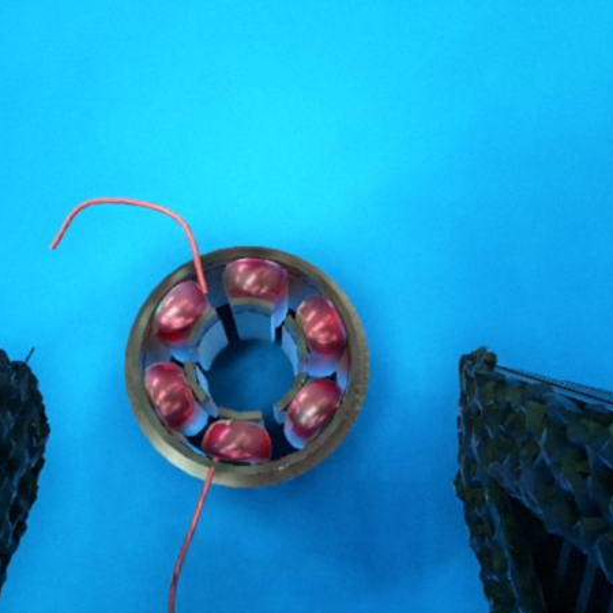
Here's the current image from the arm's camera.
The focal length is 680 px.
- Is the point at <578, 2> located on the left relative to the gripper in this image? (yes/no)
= No.
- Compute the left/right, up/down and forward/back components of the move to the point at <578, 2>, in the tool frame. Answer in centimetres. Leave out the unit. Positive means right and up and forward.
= +6.5, +5.3, +6.9
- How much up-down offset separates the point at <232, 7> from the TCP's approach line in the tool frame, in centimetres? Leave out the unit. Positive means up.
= +5.2
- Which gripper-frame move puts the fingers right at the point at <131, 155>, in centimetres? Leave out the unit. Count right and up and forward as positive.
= -2.4, +2.6, +4.8
